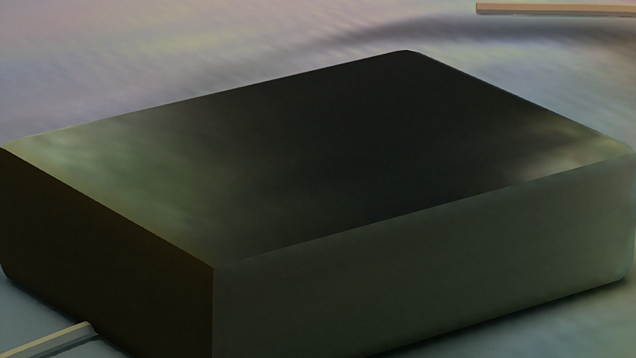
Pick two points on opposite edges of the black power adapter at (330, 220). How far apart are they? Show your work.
Real size ≈ 12.8 cm
Opposite edges: (29, 290), (634, 150)
Size in pixels = √((634 - 29)² + (290 - 150)²) = 621 px
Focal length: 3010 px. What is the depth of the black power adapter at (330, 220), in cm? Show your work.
Depth = focal length · real size / size in pixels = 3010 · 12.8 / 621 = 62.0 cm
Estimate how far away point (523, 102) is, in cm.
64.9
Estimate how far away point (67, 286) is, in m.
0.61
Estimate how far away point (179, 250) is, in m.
0.57
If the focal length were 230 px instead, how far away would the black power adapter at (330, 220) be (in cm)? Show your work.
Depth = focal length · real size / size in pixels = 230 · 12.8 / 621 = 4.7 cm
